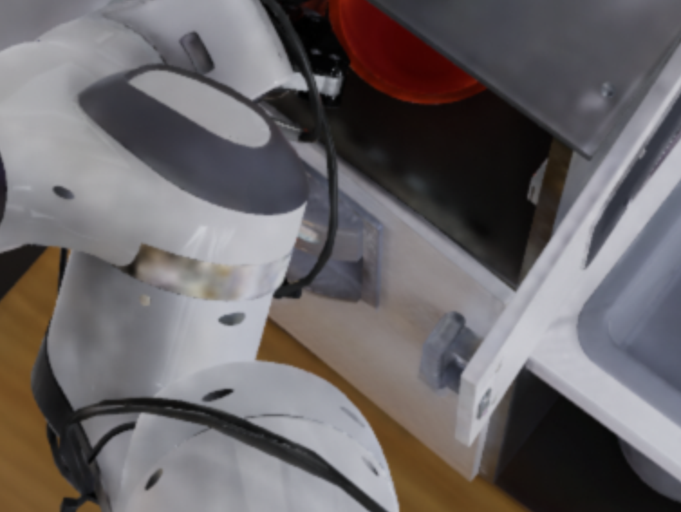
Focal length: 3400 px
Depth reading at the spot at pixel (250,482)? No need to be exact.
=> ~1.3 m
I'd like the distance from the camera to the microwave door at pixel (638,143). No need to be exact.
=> ~1.6 m
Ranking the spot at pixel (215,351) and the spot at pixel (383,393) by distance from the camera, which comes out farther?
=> The spot at pixel (383,393)
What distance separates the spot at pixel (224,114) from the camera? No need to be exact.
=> ~1.5 m
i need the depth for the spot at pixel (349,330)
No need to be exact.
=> ~2.2 m
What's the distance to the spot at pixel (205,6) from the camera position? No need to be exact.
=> ~1.6 m
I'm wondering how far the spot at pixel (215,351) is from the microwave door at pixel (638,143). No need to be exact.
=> ~0.2 m
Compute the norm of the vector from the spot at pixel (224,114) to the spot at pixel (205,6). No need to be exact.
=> ~0.1 m
